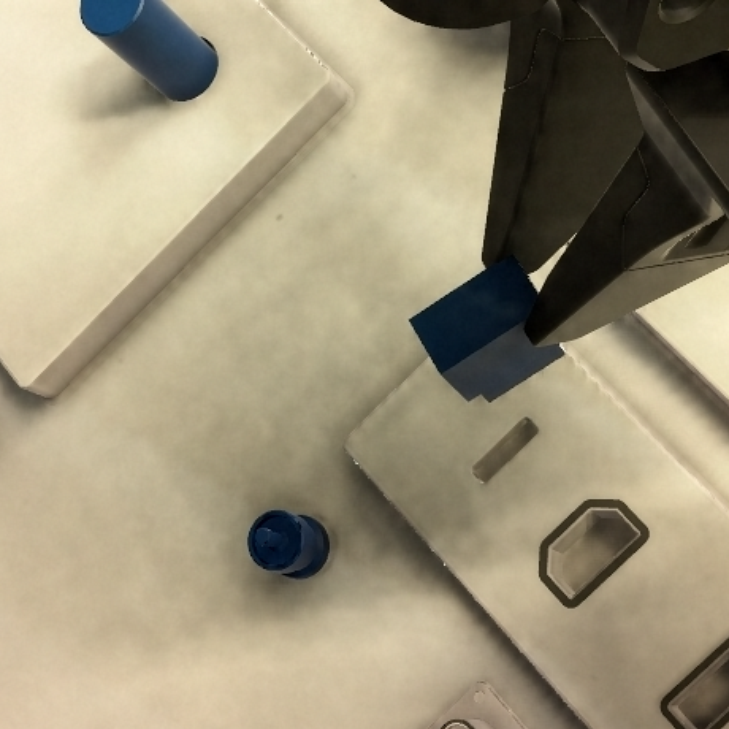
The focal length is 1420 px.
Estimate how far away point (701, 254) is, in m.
0.21
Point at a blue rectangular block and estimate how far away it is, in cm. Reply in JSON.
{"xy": [495, 347], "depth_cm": 23.9}
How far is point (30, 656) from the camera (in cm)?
33.7
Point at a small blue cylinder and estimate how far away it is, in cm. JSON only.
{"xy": [160, 30], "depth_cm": 31.5}
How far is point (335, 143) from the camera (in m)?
0.34
